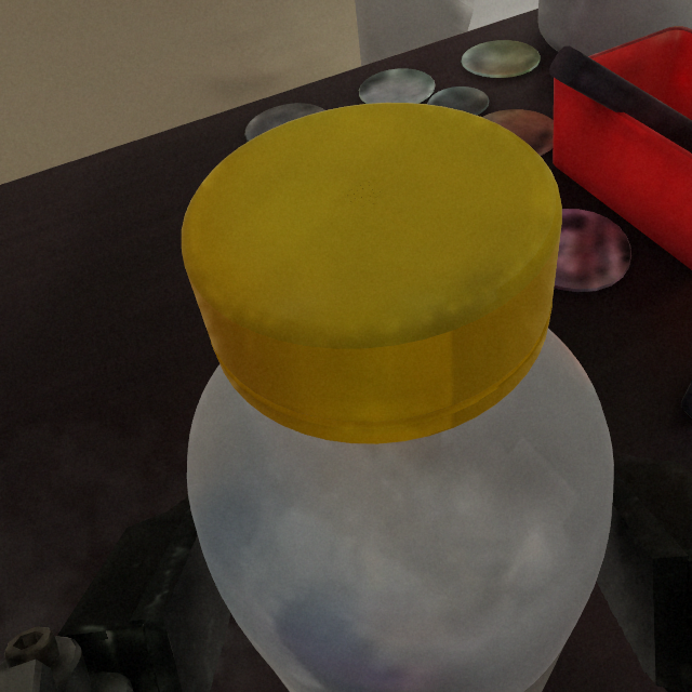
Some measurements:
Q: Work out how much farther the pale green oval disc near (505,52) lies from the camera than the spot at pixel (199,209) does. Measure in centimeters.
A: 39.1cm
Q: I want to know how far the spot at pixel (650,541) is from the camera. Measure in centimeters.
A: 8.0cm
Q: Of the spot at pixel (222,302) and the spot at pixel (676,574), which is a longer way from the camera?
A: The spot at pixel (676,574)
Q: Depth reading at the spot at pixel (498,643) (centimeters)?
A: 7.7cm
